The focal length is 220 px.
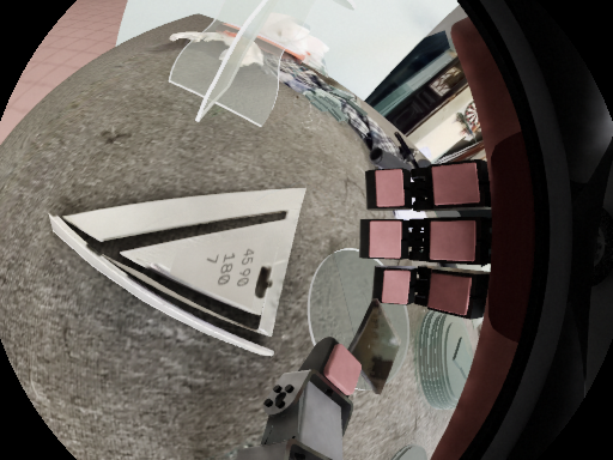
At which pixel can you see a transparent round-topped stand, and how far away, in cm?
(250, 73), 22.4 cm

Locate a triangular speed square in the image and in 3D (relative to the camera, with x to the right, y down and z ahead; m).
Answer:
[213, 258], at (-0.071, 0.021, 0.160)

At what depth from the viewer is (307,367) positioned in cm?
9.6

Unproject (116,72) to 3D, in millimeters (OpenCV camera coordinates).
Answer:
(-262, -218, 173)

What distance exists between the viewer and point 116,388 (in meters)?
0.079

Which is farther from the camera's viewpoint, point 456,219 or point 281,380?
point 456,219

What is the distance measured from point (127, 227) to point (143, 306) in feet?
0.189

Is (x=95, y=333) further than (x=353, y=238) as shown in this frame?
No

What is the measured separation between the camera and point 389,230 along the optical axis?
0.134 m

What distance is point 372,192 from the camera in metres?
0.139

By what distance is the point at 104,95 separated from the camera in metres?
0.153

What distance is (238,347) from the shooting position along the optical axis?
14.6 centimetres

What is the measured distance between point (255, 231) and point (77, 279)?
6.12 inches

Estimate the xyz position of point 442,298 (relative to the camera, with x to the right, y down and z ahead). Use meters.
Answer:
(0.086, 0.044, 0.120)

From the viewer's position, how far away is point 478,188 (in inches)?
3.89

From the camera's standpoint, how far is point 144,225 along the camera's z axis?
0.443ft

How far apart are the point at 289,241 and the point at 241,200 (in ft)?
0.196

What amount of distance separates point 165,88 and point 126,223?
21.4 centimetres

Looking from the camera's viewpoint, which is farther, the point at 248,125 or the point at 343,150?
the point at 343,150
